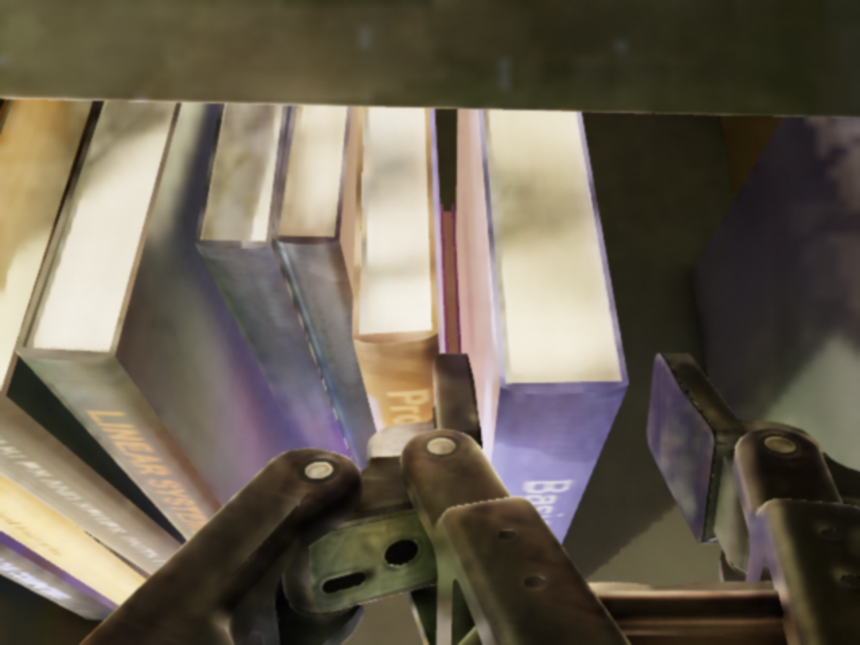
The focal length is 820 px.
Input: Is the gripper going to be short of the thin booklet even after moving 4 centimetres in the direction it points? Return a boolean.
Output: true
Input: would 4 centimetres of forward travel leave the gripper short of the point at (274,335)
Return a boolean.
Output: true
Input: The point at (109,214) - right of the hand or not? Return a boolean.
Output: false
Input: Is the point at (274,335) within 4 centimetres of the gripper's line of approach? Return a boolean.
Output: false
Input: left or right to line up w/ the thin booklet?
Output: left
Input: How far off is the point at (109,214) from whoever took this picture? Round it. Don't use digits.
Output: eighteen centimetres
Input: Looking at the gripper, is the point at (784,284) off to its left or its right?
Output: right
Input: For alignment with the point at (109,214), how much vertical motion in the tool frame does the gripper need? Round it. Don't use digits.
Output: three centimetres up
